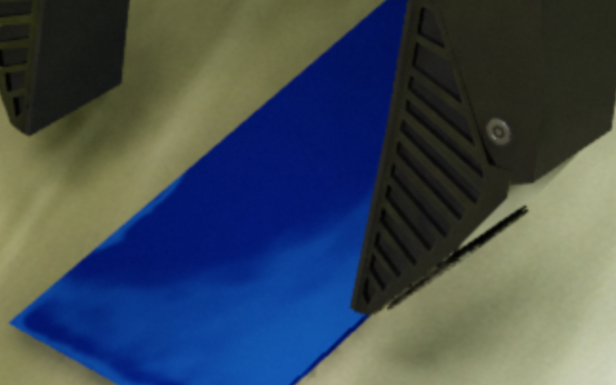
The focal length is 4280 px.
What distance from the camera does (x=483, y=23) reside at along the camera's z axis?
70.5 cm

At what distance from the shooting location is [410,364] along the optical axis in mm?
772

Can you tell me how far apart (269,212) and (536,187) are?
0.255 feet

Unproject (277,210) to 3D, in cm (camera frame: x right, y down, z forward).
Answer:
(-0.6, 0.3, 79.8)

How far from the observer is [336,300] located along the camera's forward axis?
78.0cm

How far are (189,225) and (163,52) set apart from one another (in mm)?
53

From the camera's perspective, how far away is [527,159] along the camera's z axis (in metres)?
0.710

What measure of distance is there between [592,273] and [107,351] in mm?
92

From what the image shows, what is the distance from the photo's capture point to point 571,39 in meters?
0.706

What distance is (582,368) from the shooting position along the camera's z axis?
77.2 cm

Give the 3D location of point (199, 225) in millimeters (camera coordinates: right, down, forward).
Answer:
(-20, 6, 794)

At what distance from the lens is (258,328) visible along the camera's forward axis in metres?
0.774

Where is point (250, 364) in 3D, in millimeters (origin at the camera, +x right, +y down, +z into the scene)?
(-10, 31, 767)

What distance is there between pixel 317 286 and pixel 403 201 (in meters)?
0.058

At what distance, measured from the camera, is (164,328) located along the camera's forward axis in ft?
2.539

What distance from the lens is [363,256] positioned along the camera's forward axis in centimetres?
73.9
